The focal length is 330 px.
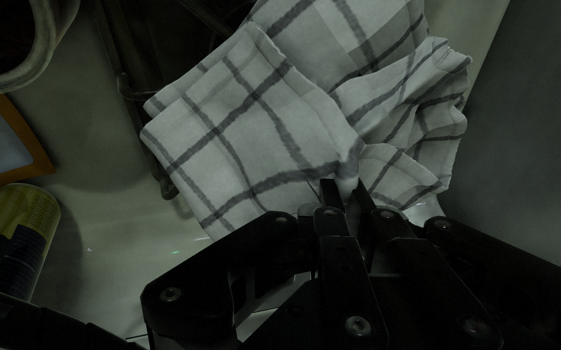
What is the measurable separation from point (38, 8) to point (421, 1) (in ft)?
0.56

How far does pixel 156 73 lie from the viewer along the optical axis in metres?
0.26

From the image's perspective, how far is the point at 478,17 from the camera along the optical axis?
252mm

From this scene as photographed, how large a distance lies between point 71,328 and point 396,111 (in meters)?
0.16

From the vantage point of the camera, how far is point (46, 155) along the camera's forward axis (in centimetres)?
26.8

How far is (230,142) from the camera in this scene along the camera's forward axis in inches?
7.54

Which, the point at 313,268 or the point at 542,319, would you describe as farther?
the point at 313,268

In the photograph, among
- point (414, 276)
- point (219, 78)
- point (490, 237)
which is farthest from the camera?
point (219, 78)

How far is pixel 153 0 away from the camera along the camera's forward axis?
226mm

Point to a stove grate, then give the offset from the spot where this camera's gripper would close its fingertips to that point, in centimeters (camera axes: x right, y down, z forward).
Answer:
(139,94), offset (-11.7, -6.1, 3.9)

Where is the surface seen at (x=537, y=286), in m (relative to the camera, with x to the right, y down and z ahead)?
(0.072, 0.031, 0.094)

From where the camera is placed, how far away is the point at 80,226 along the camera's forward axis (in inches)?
12.72

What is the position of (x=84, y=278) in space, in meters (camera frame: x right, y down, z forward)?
(-0.185, 0.097, 0.314)

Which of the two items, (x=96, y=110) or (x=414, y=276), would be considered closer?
(x=414, y=276)

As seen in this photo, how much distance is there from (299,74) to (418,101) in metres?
0.07

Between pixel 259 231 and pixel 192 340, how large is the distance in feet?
0.13

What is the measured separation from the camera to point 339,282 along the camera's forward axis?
0.08 metres

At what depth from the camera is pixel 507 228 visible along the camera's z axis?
1.054 ft
